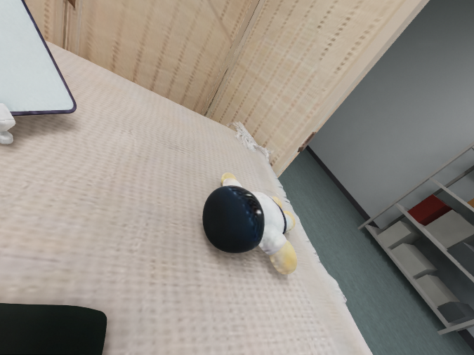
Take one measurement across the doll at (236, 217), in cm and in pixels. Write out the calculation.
Physical size ≈ 12.7 cm
Edge pixels: (205, 201), (292, 246)
Size in pixels = √((292 − 205)² + (246 − 201)²) = 98 px
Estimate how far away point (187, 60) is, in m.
0.686
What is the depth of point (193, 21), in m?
0.613
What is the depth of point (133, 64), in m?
0.598
